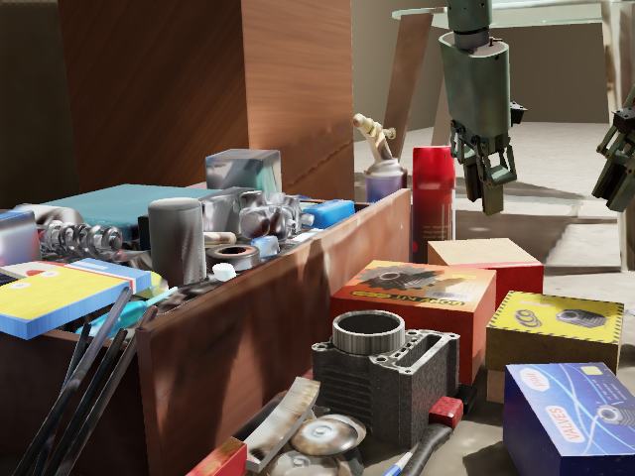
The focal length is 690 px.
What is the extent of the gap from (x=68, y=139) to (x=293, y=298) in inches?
54.84

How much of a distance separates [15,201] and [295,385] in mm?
1414

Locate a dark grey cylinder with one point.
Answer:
(172,237)

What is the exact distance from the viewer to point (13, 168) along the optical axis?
5.832ft

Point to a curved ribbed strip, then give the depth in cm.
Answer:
(256, 447), 52.3 cm

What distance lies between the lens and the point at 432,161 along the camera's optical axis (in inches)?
41.90

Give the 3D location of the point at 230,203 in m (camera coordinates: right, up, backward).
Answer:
(-0.123, 0.049, -0.976)

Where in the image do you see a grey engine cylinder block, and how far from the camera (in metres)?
(384, 373), 0.623 metres

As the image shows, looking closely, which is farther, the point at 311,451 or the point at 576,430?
the point at 311,451

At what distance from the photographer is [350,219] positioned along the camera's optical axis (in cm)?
86.2

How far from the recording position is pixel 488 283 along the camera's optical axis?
817mm

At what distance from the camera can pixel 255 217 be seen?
3.039 ft

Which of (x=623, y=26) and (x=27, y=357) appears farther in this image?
(x=623, y=26)

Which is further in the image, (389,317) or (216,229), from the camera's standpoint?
(216,229)

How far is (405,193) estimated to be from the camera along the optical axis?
1.04 m

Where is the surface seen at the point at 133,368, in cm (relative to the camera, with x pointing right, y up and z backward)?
(-14.5, -10.3, -54.0)

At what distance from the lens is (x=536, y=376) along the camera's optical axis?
59.3cm

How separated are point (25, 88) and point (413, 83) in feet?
3.54

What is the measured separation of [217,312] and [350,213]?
50.3 centimetres

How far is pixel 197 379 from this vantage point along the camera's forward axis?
0.58 meters
